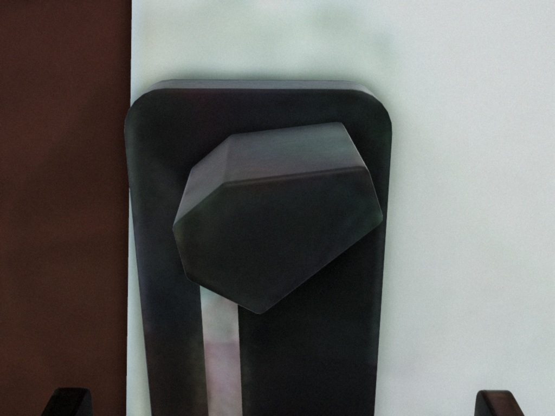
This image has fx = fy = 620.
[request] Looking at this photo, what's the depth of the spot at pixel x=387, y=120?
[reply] 141 mm
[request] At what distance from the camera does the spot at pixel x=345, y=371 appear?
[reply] 165 mm
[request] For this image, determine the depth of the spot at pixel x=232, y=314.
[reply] 158 mm
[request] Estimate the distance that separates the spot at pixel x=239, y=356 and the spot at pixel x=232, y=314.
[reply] 13 mm
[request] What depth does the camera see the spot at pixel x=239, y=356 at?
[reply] 163 mm
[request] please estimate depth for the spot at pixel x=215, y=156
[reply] 134 mm
